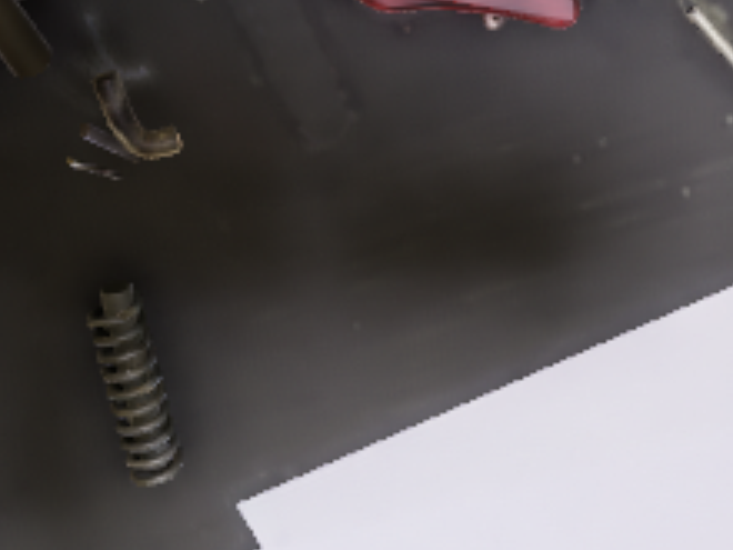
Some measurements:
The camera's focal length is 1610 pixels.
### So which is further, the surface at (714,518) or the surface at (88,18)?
The surface at (714,518).

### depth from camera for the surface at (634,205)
0.395 m.

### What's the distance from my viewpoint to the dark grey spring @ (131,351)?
0.379 m.

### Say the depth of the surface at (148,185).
0.383 m.

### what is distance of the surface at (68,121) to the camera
0.375 m.

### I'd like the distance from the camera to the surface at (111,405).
0.393 m.

